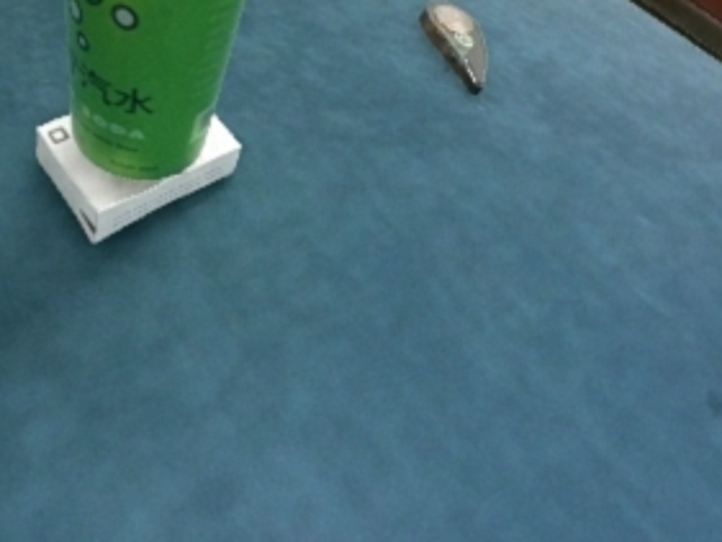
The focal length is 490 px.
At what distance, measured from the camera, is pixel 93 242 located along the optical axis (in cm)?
18.1

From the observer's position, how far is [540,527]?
0.224m

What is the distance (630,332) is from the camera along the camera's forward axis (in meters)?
0.299

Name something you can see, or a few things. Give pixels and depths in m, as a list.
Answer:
- teardrop shaped correction tape [445, 26]: 0.355 m
- white box [93, 206]: 0.169 m

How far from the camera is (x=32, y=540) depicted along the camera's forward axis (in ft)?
0.461

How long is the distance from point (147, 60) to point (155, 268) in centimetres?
9.2

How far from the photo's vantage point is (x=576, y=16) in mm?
476

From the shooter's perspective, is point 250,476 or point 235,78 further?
point 235,78

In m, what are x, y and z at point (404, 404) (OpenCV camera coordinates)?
(0.013, 0.051, 0.220)

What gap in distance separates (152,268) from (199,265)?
20 millimetres

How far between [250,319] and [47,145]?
11.1 centimetres

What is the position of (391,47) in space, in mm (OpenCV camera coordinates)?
(19, -158, 337)

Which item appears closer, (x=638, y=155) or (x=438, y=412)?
(x=438, y=412)

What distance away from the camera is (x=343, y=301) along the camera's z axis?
0.746 feet

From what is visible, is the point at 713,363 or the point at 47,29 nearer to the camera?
the point at 47,29

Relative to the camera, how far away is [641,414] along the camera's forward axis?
0.902 ft

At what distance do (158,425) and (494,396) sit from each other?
14.3 cm

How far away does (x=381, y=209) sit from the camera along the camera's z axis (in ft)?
0.863
